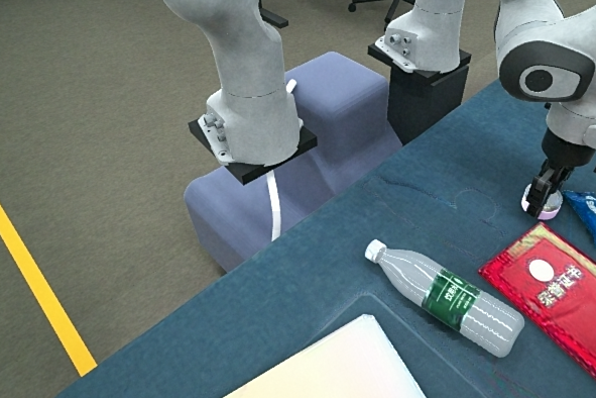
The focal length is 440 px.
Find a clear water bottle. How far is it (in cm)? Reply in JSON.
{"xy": [479, 308], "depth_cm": 55.6}
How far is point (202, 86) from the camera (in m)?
2.300
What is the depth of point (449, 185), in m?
0.804
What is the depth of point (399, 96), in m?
1.158
